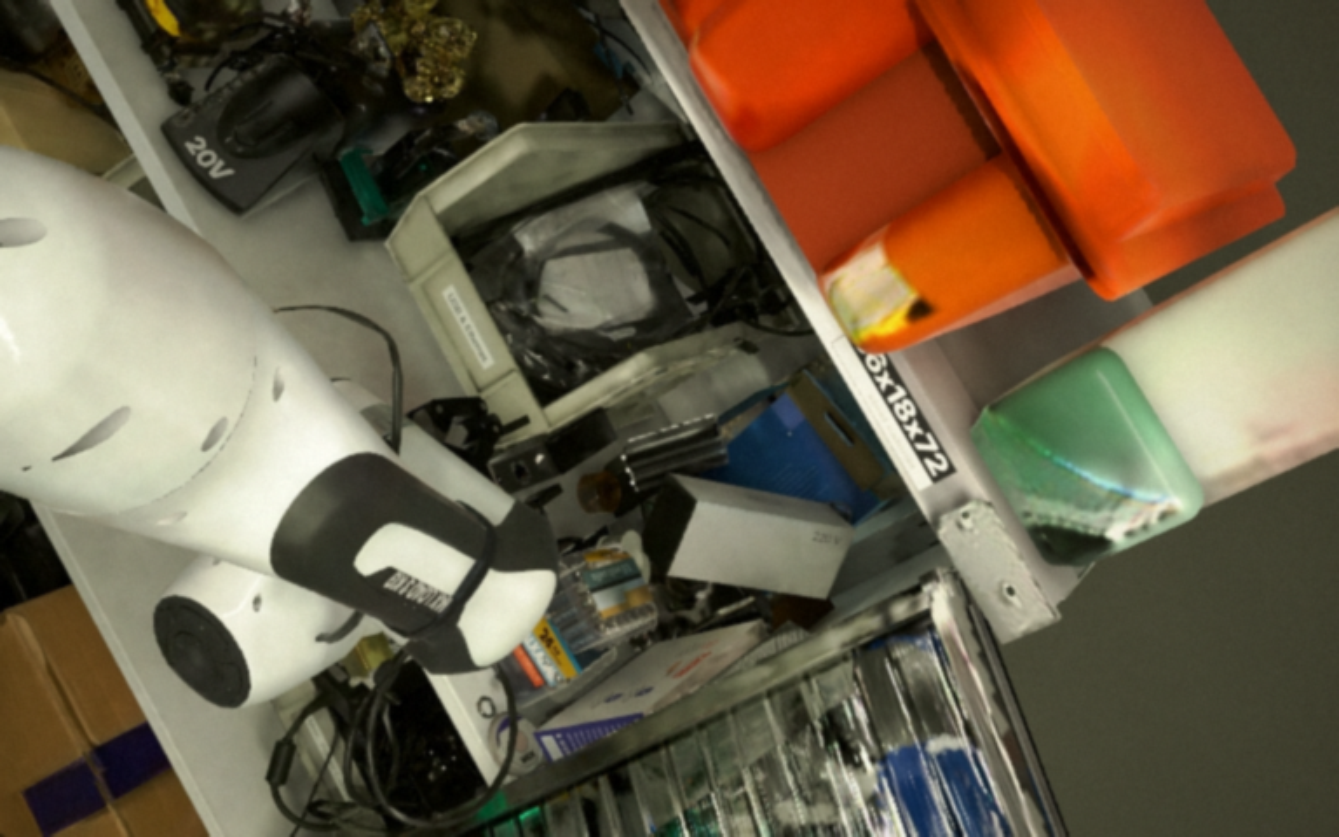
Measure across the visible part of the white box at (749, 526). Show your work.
True size ≈ 7.6 cm
Edges: (738, 585), (757, 489)
Size in pixels = √((757 − 738)² + (585 − 489)²) = 98 px
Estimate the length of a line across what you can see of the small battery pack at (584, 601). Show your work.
True size ≈ 7.3 cm
Edges: (549, 616), (643, 578)
Size in pixels = √((643 − 549)² + (616 − 578)²) = 101 px
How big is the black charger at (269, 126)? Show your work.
True size ≈ 11.4 cm
Edges: (193, 177), (322, 92)
Size in pixels = √((322 − 193)² + (177 − 92)²) = 154 px
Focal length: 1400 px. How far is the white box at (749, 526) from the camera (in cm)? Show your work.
Depth = focal length × true size ÷ size in pixels = 1400 × 7.6 ÷ 98 = 108.6 cm
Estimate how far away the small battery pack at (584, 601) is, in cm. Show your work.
Depth = focal length × true size ÷ size in pixels = 1400 × 7.3 ÷ 101 = 101.2 cm
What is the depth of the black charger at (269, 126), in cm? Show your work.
Depth = focal length × true size ÷ size in pixels = 1400 × 11.4 ÷ 154 = 103.6 cm
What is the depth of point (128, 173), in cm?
120.2
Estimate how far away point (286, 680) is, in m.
0.74
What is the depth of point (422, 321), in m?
1.12
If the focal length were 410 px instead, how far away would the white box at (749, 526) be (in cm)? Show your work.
Depth = focal length × true size ÷ size in pixels = 410 × 7.6 ÷ 98 = 31.8 cm
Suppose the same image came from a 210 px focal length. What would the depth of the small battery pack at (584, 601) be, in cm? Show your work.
Depth = focal length × true size ÷ size in pixels = 210 × 7.3 ÷ 101 = 15.2 cm
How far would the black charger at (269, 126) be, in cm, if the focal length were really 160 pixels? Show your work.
Depth = focal length × true size ÷ size in pixels = 160 × 11.4 ÷ 154 = 11.8 cm
